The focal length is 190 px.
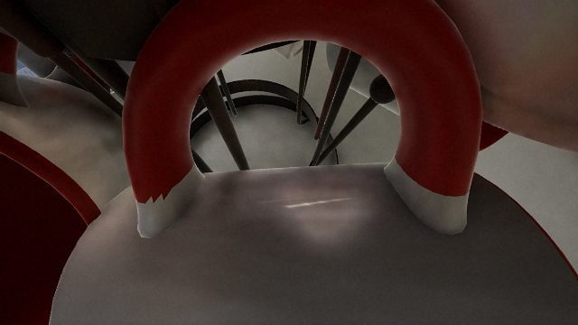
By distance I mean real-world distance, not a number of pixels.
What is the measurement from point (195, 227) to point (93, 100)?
96 millimetres

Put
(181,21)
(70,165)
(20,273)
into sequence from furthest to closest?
1. (20,273)
2. (70,165)
3. (181,21)

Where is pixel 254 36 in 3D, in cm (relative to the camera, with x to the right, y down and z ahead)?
(-0.5, -2.0, 2.9)

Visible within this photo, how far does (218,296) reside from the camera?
39mm

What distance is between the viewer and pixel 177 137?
1.73 inches

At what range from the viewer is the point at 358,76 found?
12.2 centimetres

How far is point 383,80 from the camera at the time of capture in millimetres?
77

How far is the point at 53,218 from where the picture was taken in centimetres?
10.1

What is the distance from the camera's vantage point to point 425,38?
26 mm

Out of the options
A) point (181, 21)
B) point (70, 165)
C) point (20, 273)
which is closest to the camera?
point (181, 21)

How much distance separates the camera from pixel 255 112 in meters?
0.259

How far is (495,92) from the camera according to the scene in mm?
35

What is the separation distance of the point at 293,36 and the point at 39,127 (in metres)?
0.070

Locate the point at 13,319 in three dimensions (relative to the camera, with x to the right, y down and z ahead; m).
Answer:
(-0.095, 0.054, 0.064)

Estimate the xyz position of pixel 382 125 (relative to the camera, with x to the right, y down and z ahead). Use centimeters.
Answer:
(13.1, -5.1, 26.0)

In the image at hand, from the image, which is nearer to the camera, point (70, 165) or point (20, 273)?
point (70, 165)

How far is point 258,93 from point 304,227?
0.856 feet

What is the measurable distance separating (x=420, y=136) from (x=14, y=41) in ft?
0.328

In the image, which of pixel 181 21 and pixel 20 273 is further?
pixel 20 273

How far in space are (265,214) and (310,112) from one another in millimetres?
157

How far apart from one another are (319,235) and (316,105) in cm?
25.0

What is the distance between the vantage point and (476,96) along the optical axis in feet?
0.096
